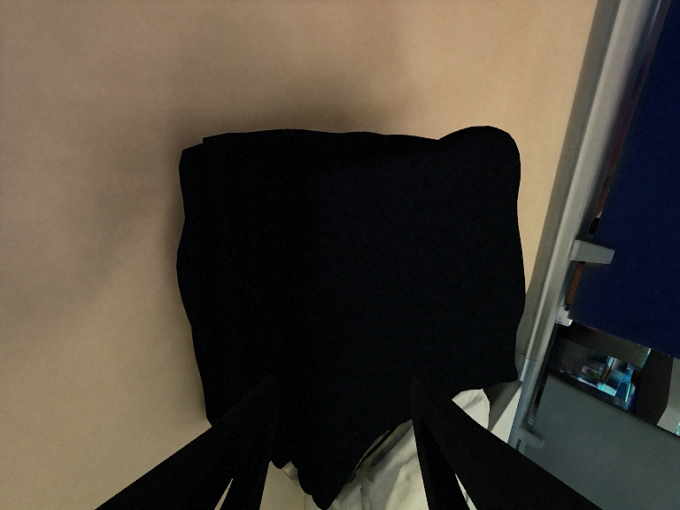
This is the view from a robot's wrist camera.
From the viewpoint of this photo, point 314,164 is 8.8 centimeters away.
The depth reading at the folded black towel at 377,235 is 11.1 centimeters.
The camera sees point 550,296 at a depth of 71.6 centimeters.
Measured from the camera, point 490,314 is 18.1 centimeters away.
